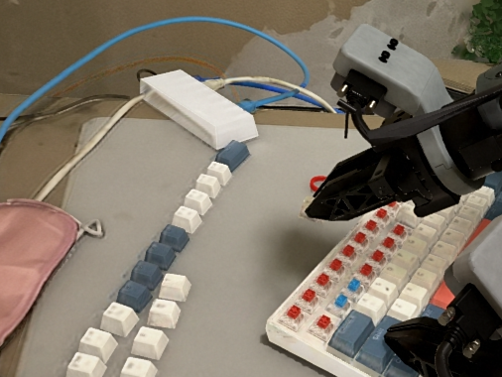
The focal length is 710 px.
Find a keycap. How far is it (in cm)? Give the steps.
Position in the image: (92, 371)
Opposite edges: (68, 365), (102, 376)
Size in pixels = √((102 − 68)² + (376 − 365)²) = 36 px
Real size ≈ 2.1 cm
Distance from the camera = focal length × real size / size in pixels = 710 × 2.1 / 36 = 41.4 cm
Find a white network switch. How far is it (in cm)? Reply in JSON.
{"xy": [171, 93], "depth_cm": 68.1}
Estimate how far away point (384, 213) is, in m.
0.550
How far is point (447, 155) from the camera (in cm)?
41.3
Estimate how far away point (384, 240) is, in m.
0.529
